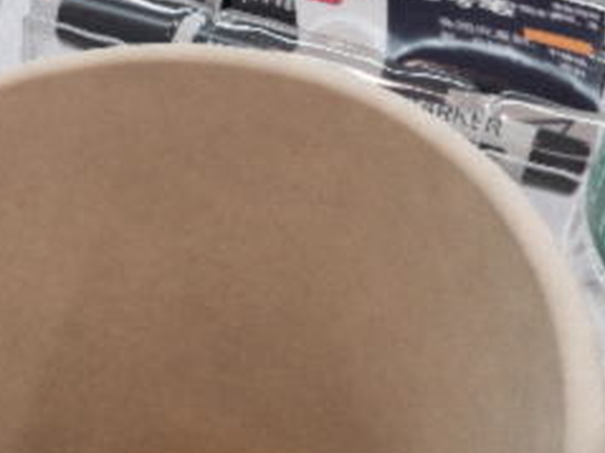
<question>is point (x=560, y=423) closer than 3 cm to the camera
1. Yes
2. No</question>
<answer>2</answer>
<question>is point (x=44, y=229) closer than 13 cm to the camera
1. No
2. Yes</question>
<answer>2</answer>
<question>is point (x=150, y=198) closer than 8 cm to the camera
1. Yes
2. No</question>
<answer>2</answer>
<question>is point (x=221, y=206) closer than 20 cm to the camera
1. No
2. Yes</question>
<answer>2</answer>
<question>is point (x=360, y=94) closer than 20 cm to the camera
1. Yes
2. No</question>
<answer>1</answer>
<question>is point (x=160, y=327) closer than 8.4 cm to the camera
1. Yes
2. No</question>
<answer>2</answer>
